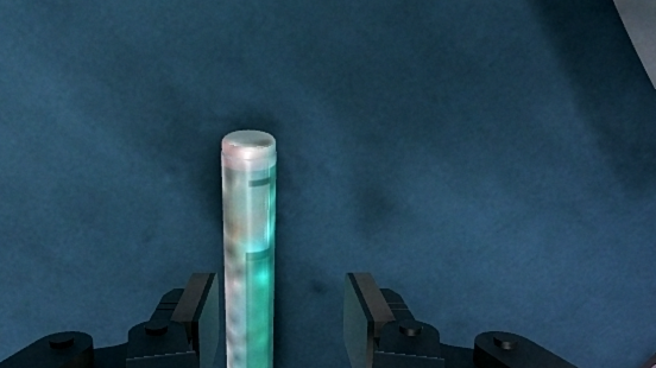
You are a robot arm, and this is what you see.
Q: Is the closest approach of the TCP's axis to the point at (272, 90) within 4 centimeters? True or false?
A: False
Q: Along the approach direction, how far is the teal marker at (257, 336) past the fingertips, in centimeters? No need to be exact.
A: 3 centimeters
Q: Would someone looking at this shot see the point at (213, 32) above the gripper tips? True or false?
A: True
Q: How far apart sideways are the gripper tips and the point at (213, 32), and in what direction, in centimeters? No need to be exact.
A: Left 2 centimeters
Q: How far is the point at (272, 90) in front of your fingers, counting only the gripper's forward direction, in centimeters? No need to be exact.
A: 3 centimeters
